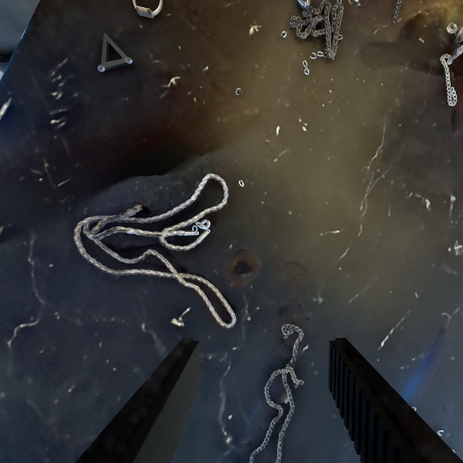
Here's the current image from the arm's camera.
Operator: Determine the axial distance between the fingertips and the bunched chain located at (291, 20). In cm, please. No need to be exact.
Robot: Still 5 cm.
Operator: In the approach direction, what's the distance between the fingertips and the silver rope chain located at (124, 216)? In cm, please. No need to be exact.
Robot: Something like 3 cm.
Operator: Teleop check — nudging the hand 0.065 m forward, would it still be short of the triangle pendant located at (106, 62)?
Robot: no
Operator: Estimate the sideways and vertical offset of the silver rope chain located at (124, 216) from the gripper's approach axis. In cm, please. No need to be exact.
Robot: Move the gripper 8 cm left and 6 cm up.
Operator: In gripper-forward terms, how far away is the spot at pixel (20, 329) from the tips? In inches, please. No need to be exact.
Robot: 2 in more.
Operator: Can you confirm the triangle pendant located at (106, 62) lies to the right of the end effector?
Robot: no
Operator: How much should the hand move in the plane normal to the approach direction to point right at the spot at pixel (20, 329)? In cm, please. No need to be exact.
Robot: In the gripper's own frame, pointing the fingers straight at the spot at pixel (20, 329) calls for a shift of 16 cm left and 1 cm down.
